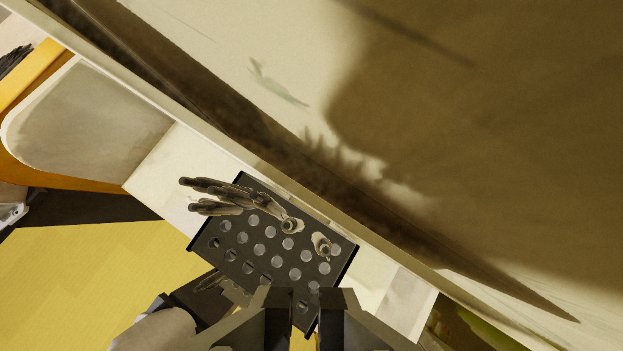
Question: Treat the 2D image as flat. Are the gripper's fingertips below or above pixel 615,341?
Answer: Above.

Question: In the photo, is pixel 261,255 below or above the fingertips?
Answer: Above.

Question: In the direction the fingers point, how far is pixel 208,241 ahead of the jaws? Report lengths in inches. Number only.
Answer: 3.9

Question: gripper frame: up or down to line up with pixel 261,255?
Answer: down

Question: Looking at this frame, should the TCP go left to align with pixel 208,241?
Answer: Yes.

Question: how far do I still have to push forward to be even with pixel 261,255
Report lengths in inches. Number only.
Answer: 3.8

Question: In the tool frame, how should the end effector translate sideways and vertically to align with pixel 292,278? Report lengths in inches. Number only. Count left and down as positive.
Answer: [0.6, 1.4]

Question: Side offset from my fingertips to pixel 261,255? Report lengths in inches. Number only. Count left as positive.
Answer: 1.8

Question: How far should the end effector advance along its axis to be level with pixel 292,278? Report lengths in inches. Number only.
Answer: 3.9

